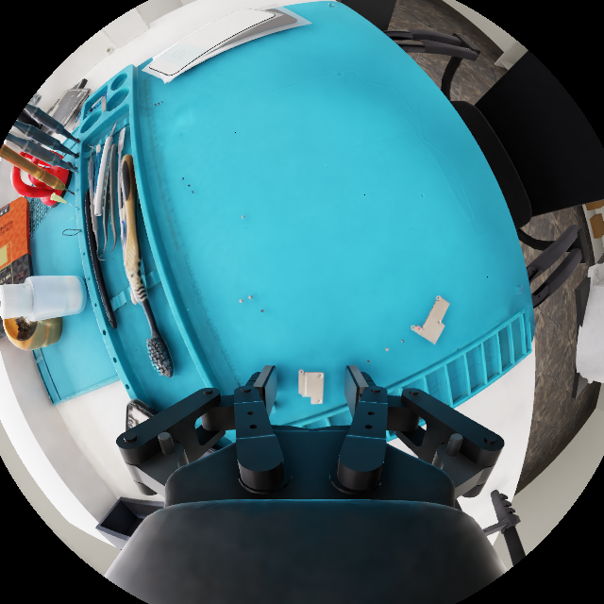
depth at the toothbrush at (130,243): 5 inches
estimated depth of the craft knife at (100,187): 5 inches
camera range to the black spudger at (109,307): 6 inches
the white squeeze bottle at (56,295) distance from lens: 5 inches
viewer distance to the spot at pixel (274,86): 5 inches
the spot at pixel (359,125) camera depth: 5 inches
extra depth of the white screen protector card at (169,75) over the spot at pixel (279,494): 3 inches
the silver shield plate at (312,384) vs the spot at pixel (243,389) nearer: the spot at pixel (243,389)
